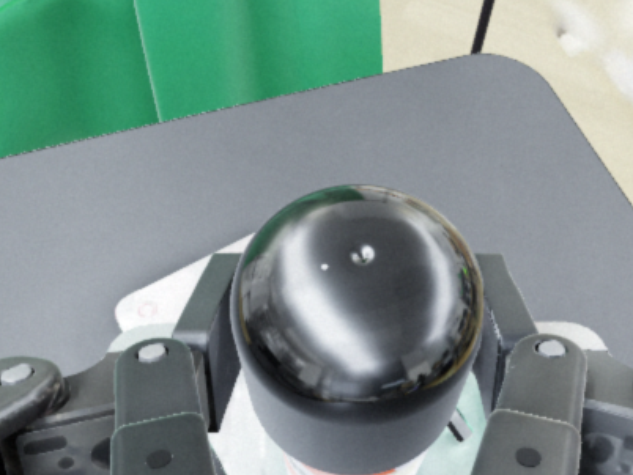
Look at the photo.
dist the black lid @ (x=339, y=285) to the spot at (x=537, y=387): 39 mm
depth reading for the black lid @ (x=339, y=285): 118 mm
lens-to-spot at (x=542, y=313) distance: 386 mm
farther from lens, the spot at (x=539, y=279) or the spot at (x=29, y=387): the spot at (x=539, y=279)
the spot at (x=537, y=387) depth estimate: 96 mm
